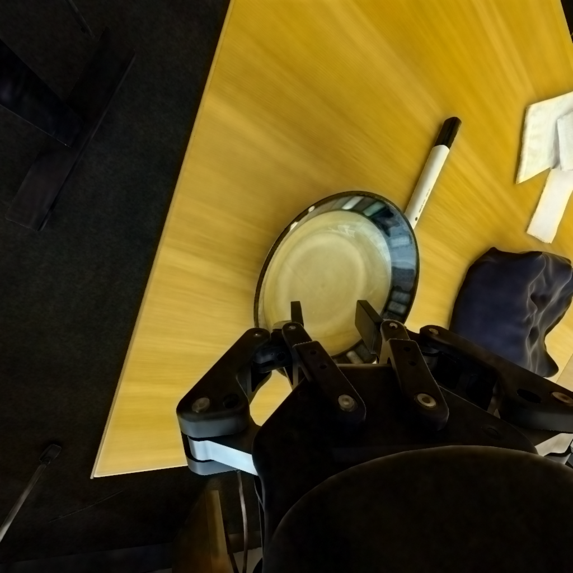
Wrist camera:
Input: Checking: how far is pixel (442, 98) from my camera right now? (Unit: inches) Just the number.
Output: 11.2
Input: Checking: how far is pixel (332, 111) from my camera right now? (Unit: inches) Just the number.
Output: 9.0
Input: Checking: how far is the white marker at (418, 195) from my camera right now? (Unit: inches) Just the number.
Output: 11.5
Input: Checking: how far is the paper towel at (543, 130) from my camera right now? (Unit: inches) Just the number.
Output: 14.8
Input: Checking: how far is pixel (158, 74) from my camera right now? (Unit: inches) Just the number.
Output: 27.8
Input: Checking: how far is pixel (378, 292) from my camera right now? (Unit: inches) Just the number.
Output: 11.4
